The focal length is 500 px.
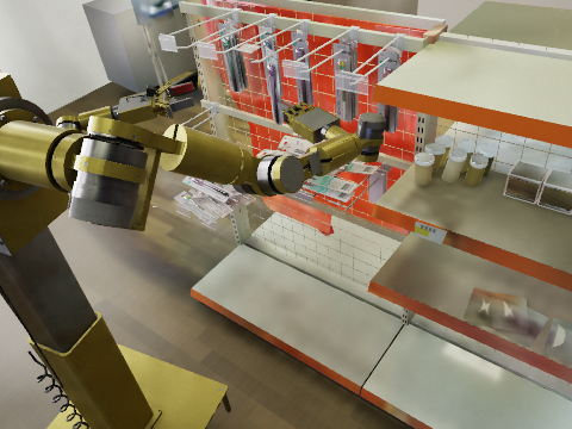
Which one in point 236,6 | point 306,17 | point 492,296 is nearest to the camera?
point 492,296

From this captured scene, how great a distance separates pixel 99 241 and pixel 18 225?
1940mm

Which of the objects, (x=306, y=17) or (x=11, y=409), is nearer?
(x=306, y=17)

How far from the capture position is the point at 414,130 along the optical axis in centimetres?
151.8

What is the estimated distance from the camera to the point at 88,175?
728 mm

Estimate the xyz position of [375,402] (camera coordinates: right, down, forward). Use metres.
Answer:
(0.323, 0.674, 1.777)

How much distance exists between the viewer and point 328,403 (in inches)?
75.23

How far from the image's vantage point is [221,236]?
2.717 metres

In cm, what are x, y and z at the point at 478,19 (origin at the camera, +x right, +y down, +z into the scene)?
(53.4, -54.1, 137.6)

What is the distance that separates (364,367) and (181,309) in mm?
933

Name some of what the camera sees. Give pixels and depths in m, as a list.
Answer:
- packet [209,200]: 1.891 m
- label holder [359,85]: 1.094 m
- bar [201,10]: 1.642 m
- flat bag [507,310]: 1.349 m

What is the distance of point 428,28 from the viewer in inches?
52.72

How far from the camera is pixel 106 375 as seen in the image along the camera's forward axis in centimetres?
137.4

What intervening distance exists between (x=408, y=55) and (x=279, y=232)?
1298 millimetres

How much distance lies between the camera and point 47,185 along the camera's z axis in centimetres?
78.7

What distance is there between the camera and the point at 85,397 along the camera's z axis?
4.472 ft

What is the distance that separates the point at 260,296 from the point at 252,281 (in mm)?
98
